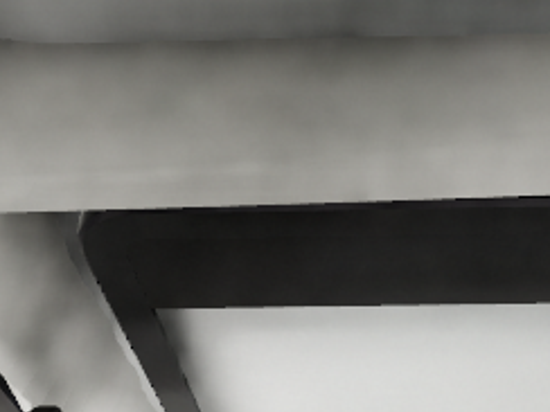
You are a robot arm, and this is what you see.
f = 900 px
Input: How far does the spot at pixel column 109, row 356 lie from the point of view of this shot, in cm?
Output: 13.1 centimetres
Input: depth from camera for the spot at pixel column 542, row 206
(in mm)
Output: 89 millimetres
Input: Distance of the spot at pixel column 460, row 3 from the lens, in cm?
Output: 7.8 centimetres
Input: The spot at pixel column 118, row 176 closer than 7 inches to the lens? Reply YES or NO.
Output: YES
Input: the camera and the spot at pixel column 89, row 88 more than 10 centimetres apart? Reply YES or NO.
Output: NO
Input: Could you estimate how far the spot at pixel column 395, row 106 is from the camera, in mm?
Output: 79 millimetres
